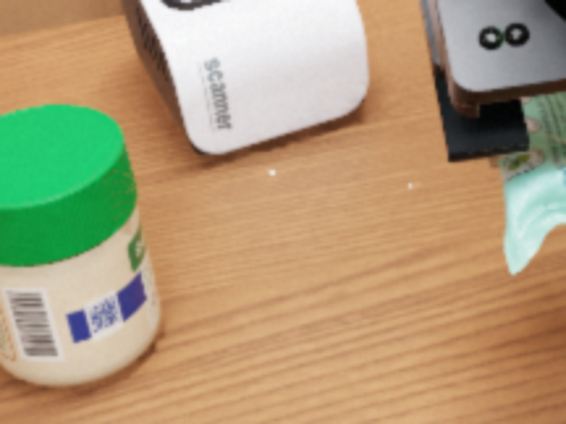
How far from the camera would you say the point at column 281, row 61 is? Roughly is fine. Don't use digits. Sixty-seven centimetres
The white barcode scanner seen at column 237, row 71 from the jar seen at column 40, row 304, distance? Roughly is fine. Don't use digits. Sixteen centimetres
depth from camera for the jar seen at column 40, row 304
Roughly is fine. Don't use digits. Fifty-five centimetres
